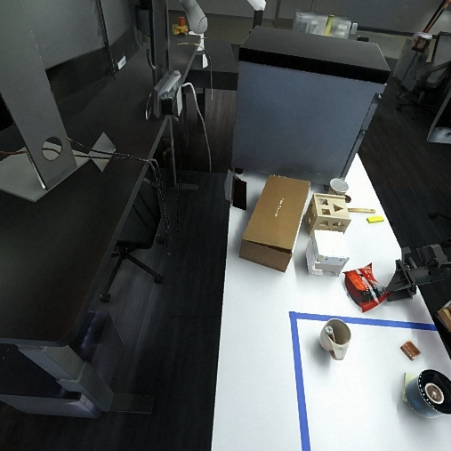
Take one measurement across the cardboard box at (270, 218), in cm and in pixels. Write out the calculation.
Real span ≈ 19.9 cm
Edges: (252, 212), (299, 228)
Span in the image = √((299 - 252)² + (228 - 212)²) = 50 px
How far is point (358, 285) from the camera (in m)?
1.04
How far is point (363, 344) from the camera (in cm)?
94.8
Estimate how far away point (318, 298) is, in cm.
105.5
